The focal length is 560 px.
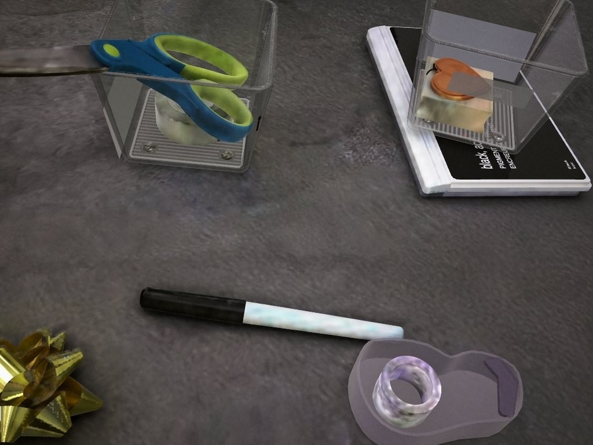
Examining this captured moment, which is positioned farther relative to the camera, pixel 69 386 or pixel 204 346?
pixel 204 346

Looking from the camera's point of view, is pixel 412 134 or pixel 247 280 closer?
pixel 247 280

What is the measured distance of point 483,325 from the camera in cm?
31.7

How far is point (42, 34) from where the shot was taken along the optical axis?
0.445 m

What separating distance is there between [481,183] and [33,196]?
28.5 cm

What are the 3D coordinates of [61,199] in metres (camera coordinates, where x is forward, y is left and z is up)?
(0.340, 0.143, 0.014)

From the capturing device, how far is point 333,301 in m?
0.315

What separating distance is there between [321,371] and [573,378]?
0.454 ft

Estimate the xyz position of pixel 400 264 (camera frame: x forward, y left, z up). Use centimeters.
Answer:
(33.8, -6.3, -2.5)

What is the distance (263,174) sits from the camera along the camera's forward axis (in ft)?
1.224

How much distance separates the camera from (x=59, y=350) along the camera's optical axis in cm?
26.5

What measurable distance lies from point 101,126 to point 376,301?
0.221 m

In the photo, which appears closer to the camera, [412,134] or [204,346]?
[204,346]

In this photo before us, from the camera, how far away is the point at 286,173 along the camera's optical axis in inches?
14.82

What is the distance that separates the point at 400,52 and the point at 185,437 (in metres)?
0.344

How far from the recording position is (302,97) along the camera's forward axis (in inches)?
17.08

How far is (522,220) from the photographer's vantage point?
0.377 metres
